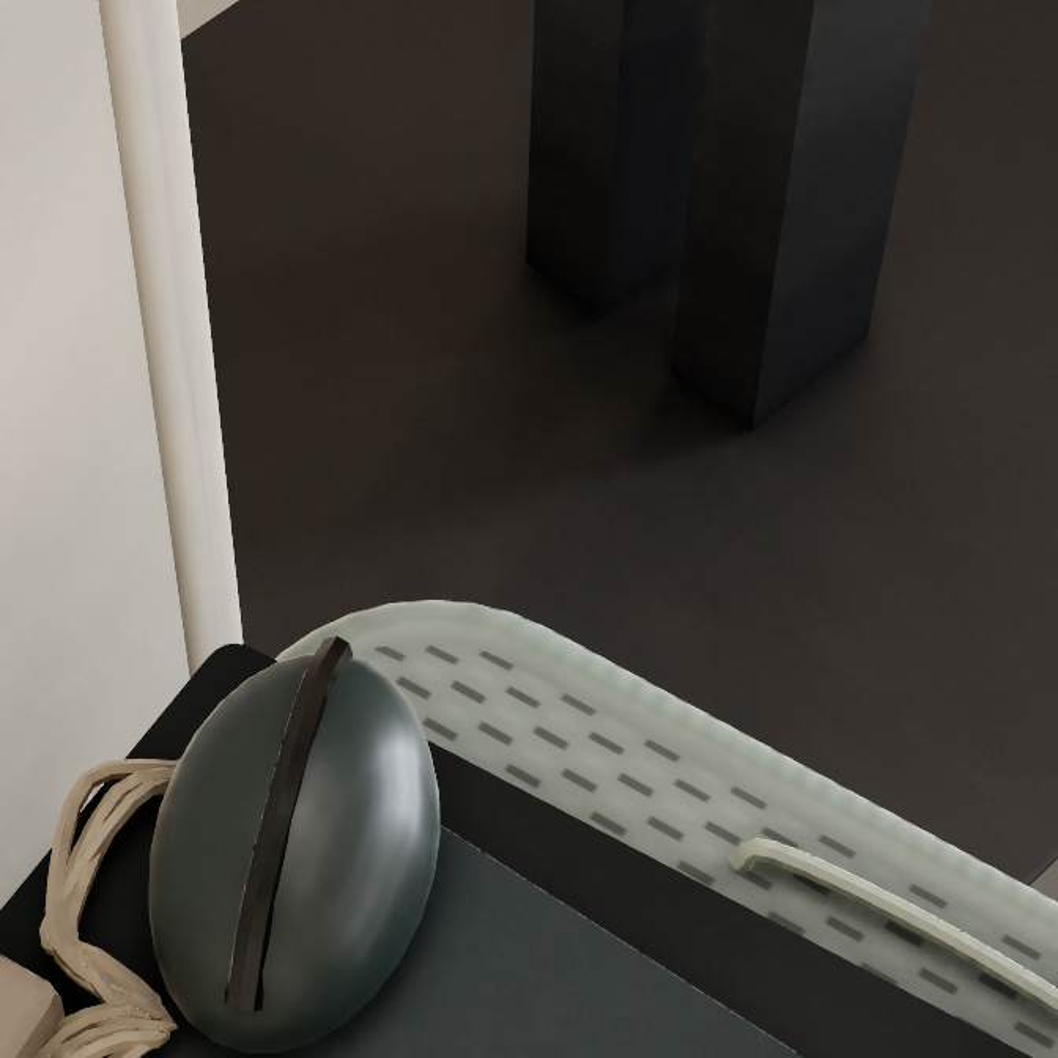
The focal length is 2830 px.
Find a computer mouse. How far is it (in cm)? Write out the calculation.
Pixel: (312, 770)
Endpoints: (203, 1033), (382, 673)
Size in the image = √((382 − 203)² + (1033 − 673)²) = 402 px
Actual size ≈ 9.1 cm
Depth = focal length × actual size / size in the image = 2830 × 9.1 / 402 = 64.1 cm
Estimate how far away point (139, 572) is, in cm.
76.3
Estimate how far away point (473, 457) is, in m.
1.290
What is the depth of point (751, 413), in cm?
127.9
